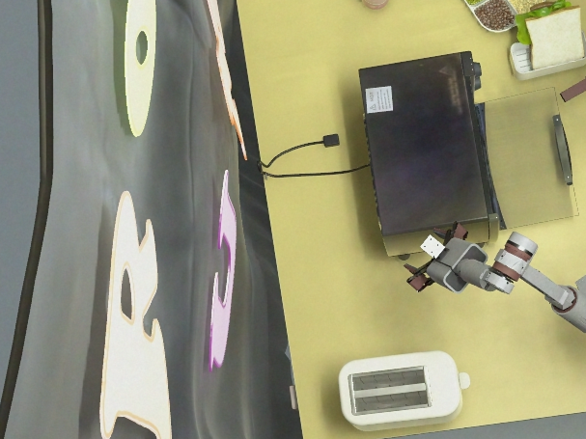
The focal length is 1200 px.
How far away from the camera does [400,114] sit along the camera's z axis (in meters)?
2.39

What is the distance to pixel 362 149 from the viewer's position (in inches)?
102.49

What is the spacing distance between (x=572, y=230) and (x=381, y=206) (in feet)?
1.43

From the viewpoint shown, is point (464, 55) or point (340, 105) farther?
point (340, 105)

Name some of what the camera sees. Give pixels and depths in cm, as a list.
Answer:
- white toaster (422, 378): 240.6 cm
- black toaster oven (429, 110): 238.5 cm
- sandwich (545, 23): 249.6 cm

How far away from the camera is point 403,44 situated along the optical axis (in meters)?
2.64

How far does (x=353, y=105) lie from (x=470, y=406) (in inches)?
27.34

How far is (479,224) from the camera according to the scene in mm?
2336

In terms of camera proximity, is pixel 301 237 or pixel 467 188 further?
pixel 301 237

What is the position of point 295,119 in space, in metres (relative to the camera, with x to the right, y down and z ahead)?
(0.006, -0.221, 2.640)

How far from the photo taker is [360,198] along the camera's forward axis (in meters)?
2.58

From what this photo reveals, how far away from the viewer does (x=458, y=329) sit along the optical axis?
2.49 meters

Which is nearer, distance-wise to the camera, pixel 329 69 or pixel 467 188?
pixel 467 188

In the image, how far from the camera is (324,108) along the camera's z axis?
8.649 ft

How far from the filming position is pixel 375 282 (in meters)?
2.53

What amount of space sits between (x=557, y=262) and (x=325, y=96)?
0.62 m

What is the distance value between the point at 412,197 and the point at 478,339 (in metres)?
0.35

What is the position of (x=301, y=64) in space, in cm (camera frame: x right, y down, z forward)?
(1.9, -34.6, 266.7)
